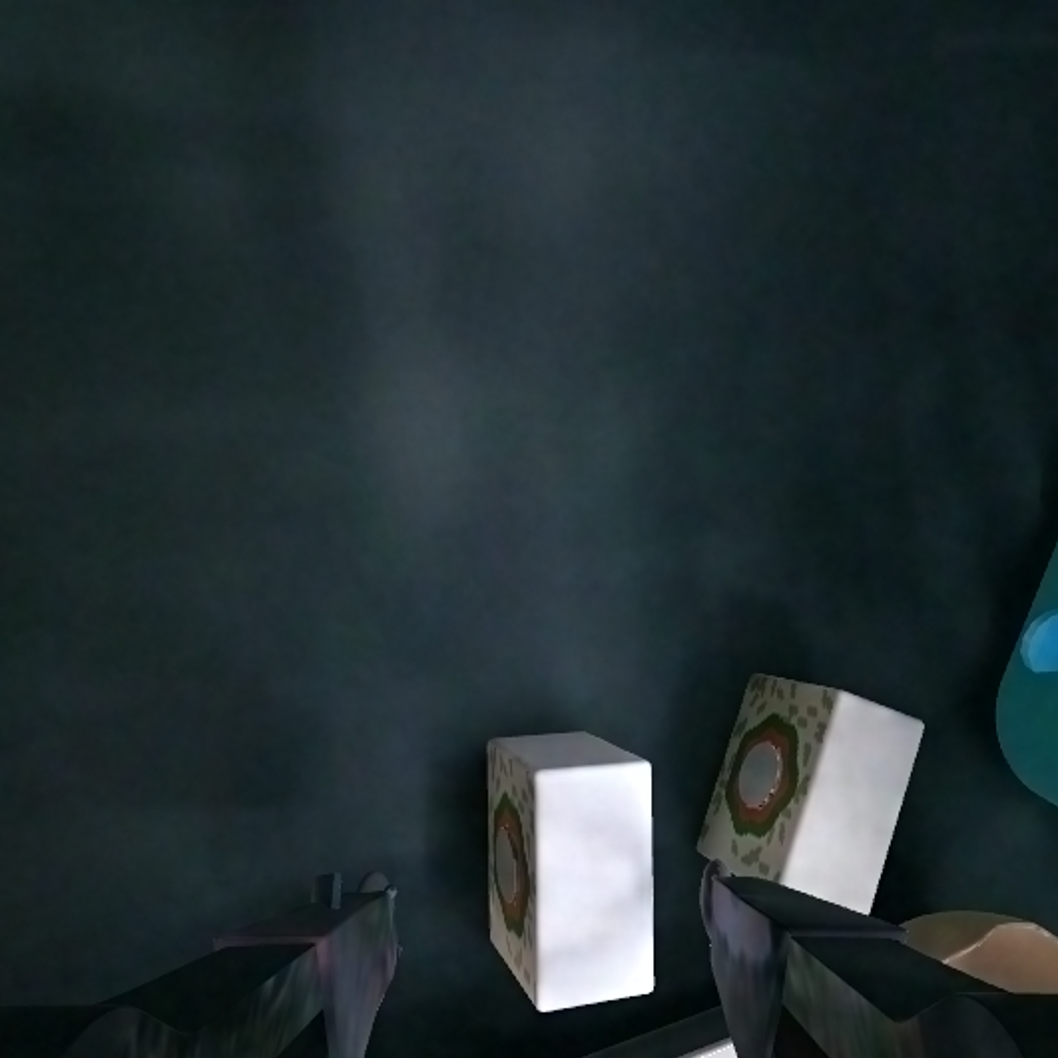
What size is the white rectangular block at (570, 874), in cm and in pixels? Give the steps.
Real size ≈ 4.3 cm
Edges: (568, 733), (573, 1005)
Size in pixels = √((573 - 568)² + (1005 - 733)²) = 272 px
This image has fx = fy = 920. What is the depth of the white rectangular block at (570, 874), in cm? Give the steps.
Distance = focal length × real size / size in pixels = 920 × 4.3 / 272 = 14.5 cm
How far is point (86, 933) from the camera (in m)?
0.143
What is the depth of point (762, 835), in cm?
15.9
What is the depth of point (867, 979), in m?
0.085
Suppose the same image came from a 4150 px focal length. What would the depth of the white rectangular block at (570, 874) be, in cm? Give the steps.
Distance = focal length × real size / size in pixels = 4150 × 4.3 / 272 = 65.6 cm
